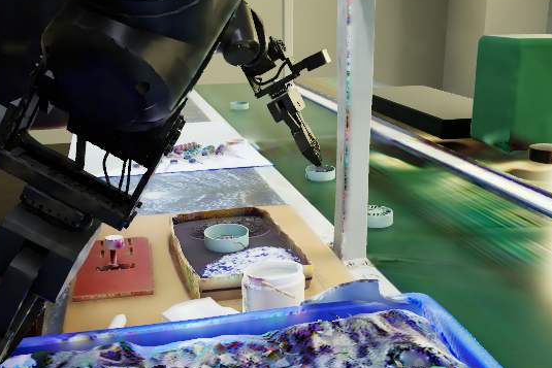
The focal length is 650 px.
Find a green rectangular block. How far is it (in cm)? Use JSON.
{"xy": [519, 91], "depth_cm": 152.5}
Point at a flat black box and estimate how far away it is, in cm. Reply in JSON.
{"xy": [436, 114], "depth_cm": 177.9}
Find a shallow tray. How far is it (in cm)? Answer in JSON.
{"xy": [180, 227], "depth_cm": 103.1}
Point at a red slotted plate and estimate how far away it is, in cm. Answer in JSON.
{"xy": [88, 289], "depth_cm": 84.0}
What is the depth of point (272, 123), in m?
2.04
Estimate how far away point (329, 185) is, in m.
1.37
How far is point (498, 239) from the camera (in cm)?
105.6
